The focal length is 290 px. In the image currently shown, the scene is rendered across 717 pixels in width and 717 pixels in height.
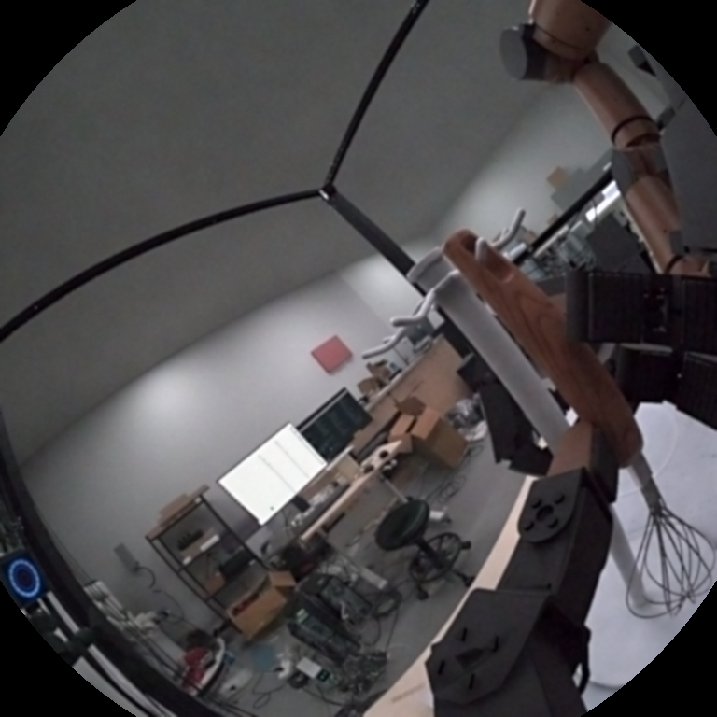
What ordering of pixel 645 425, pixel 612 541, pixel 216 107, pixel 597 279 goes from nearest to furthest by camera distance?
pixel 597 279 < pixel 612 541 < pixel 645 425 < pixel 216 107

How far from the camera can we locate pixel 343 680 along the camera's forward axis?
0.736 metres

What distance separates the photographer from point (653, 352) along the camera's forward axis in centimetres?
7.5

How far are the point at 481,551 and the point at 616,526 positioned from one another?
1.375 metres

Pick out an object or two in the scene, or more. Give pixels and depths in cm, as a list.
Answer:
- whisk (577, 365): 8.4 cm

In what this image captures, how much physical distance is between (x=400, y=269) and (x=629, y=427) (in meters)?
1.572

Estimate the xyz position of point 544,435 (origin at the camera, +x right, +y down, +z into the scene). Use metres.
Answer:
(0.106, 0.044, 0.137)

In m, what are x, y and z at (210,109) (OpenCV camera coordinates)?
(-0.842, -1.416, 1.067)

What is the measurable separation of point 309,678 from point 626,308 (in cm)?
190.5

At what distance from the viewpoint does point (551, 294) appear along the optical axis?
6.84 inches

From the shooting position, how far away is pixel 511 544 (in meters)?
0.418

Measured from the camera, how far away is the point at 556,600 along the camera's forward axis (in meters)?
0.038

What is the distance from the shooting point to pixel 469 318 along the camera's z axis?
0.451ft

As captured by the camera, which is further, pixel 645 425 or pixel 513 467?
pixel 645 425

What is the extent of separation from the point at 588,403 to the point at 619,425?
0.018 meters

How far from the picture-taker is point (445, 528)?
1535mm

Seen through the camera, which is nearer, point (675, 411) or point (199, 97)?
point (675, 411)

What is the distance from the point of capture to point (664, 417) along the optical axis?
293 millimetres
